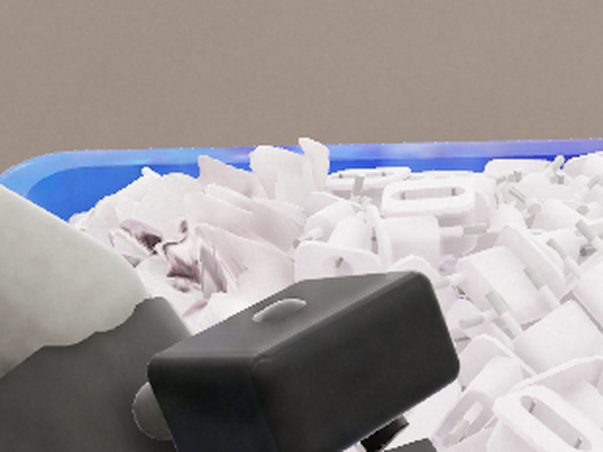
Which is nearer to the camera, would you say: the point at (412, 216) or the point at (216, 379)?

point at (216, 379)

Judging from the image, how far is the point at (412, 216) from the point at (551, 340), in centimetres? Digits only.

6.8

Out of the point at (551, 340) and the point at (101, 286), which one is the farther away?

point at (551, 340)

